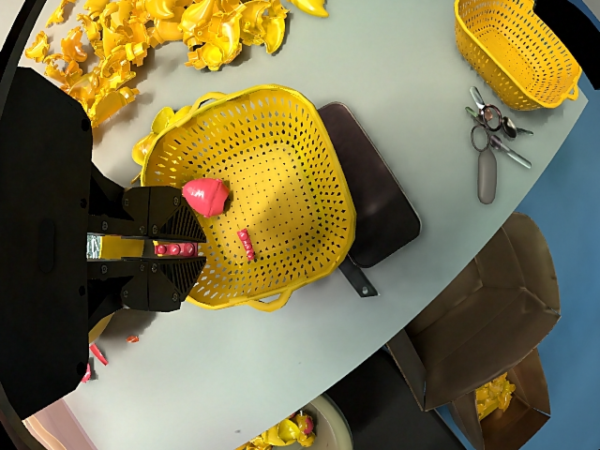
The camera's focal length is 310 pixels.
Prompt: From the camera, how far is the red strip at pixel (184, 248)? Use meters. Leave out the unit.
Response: 0.201

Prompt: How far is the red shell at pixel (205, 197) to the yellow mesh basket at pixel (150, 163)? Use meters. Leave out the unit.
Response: 0.063

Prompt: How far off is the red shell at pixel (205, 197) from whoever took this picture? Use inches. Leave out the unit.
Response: 11.1

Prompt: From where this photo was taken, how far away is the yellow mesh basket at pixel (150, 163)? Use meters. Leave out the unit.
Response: 0.252

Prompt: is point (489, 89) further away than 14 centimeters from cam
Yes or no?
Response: yes

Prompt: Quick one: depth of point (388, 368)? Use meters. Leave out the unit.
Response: 0.700

